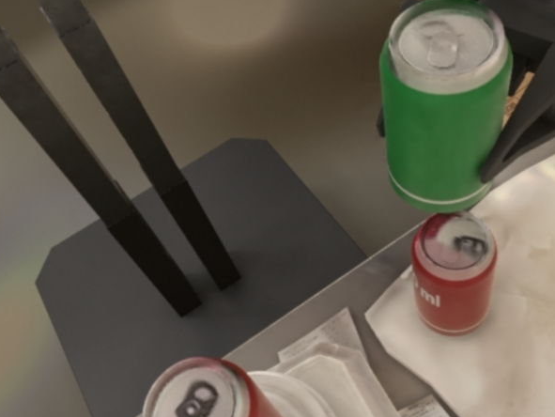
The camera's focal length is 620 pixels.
closest to cam between point (382, 18) and point (480, 74)? Going with point (480, 74).
Check which of point (253, 262) and the green can at (440, 134) is farther from the camera. Point (253, 262) is deeper.
need distance point (253, 262) to point (332, 61)
Round it. approx 0.9 m
From where this photo was taken, how far away is point (90, 129)? Round it. 2.0 m, roughly.
Of point (454, 288) and point (173, 33), which is a longer way from the camera? The more distant is point (173, 33).
